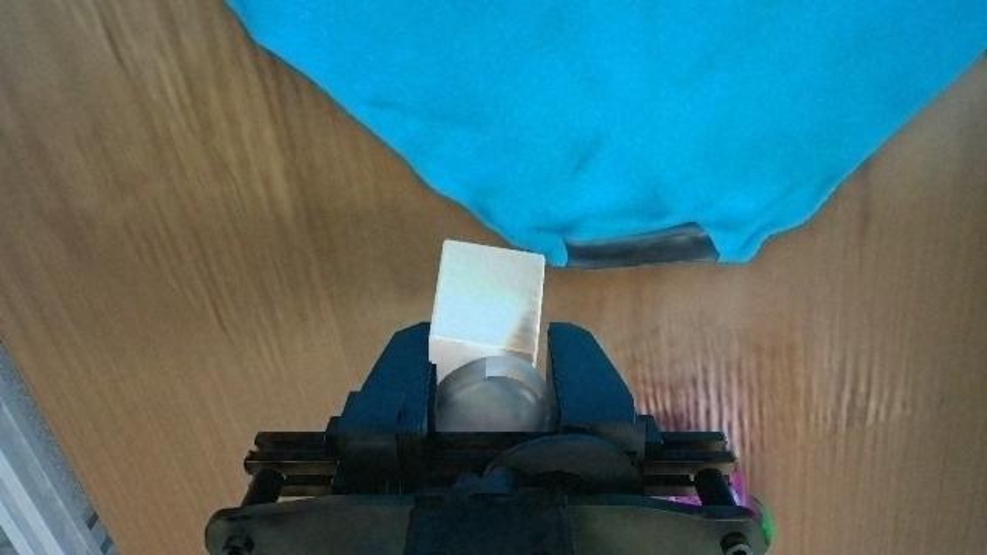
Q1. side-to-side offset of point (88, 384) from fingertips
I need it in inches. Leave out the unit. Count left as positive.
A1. 6.2

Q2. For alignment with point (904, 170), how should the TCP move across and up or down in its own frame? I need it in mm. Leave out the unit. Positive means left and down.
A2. (-141, -33)

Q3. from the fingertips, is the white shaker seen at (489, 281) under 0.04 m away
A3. Yes

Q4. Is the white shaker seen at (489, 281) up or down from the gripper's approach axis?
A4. up

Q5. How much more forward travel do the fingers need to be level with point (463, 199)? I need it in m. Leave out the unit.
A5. 0.062

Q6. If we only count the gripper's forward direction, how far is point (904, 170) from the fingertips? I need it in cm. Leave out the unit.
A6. 6.7

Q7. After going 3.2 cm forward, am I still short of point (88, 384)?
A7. Yes

